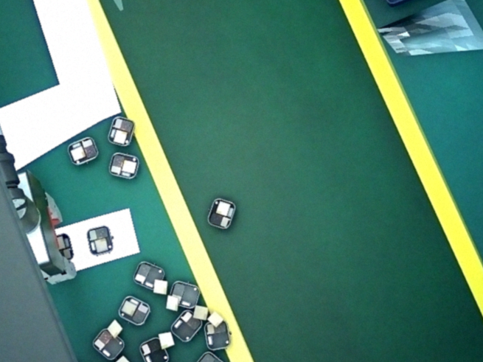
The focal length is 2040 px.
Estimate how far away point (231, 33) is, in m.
3.27
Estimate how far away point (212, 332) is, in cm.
315.9
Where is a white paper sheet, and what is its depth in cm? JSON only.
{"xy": [98, 94], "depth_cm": 326.0}
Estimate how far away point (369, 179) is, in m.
3.20
